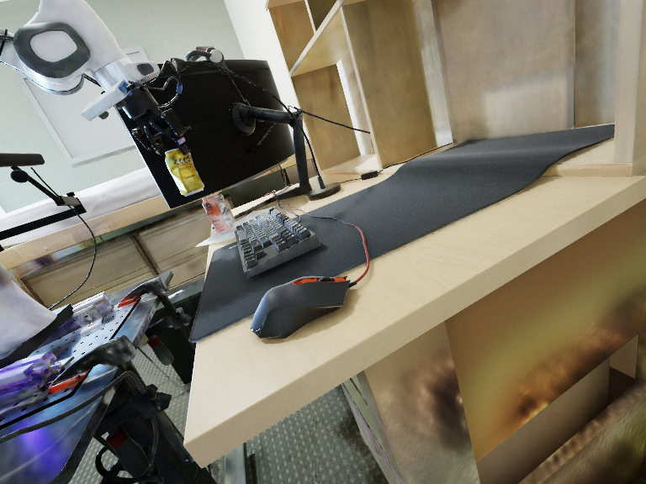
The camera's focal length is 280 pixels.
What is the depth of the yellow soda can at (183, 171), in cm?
70.0
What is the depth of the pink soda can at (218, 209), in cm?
82.6
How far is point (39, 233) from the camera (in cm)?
164.7
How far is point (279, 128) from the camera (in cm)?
123.2
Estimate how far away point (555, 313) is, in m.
0.397
